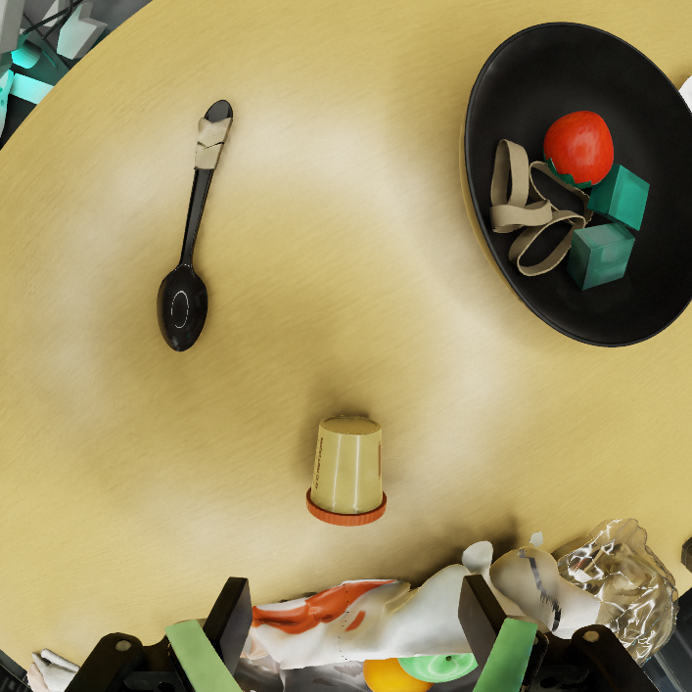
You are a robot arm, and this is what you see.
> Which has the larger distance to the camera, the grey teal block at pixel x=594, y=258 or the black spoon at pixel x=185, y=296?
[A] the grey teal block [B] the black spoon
[B] the black spoon
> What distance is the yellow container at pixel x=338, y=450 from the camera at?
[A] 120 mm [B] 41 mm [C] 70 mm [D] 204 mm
[D] 204 mm
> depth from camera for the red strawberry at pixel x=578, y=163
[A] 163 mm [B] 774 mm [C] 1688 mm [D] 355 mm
[A] 163 mm
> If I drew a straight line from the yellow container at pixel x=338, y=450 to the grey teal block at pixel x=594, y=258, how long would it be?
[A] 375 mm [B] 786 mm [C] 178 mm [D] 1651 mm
[C] 178 mm
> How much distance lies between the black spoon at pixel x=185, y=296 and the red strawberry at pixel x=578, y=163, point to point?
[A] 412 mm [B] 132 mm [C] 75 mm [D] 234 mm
[D] 234 mm
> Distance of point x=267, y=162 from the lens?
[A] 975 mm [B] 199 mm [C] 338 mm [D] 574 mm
[B] 199 mm
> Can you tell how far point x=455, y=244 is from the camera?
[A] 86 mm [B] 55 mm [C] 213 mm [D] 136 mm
[C] 213 mm
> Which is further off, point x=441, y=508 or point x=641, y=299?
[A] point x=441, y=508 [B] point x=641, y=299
[A] point x=441, y=508
